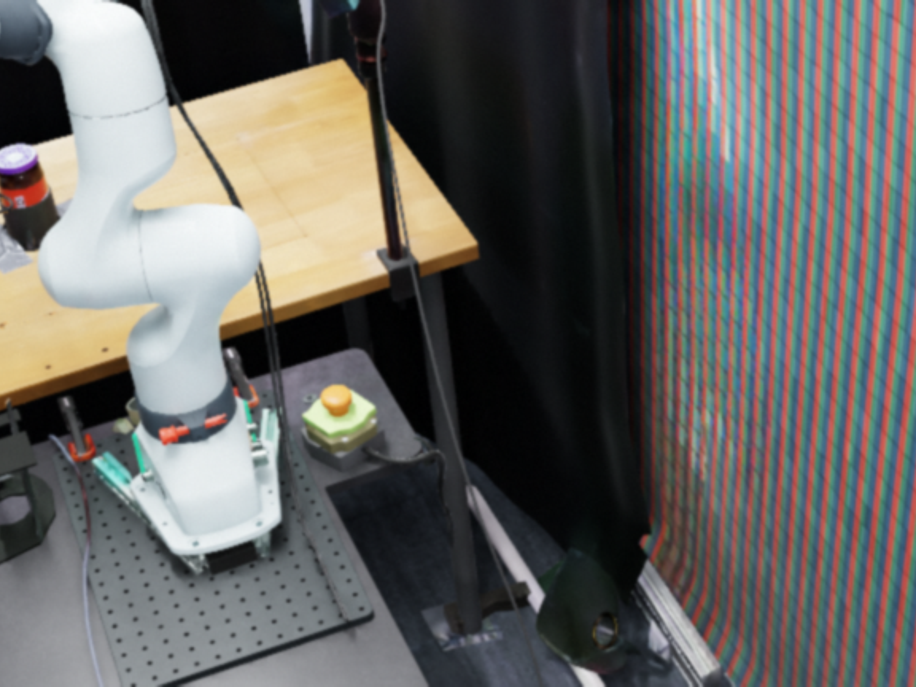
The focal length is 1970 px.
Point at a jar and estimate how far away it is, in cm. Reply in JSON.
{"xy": [26, 186], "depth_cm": 291.5}
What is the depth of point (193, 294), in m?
2.276
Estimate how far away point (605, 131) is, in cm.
280.1
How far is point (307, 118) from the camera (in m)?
3.200
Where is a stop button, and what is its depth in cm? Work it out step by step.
Position in the image: (326, 426)
Edge pixels: (313, 458), (369, 402)
Apparent span = √((369 - 313)² + (458 - 402)²) = 79 px
Physical span ≈ 10.5 cm
Depth = focal length · physical span / apparent span = 1970 · 10.5 / 79 = 261.8 cm
